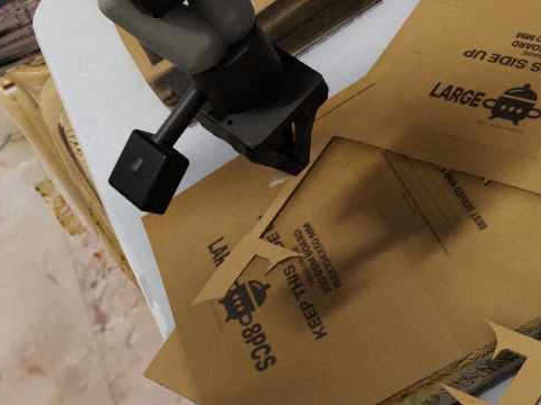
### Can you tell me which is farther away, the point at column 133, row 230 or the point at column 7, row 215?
point at column 7, row 215

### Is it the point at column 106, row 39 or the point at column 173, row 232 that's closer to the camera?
point at column 173, row 232

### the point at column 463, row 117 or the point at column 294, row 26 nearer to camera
point at column 463, row 117

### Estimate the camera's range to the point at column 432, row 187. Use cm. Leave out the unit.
96.1

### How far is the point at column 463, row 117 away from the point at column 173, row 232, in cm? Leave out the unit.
24.6

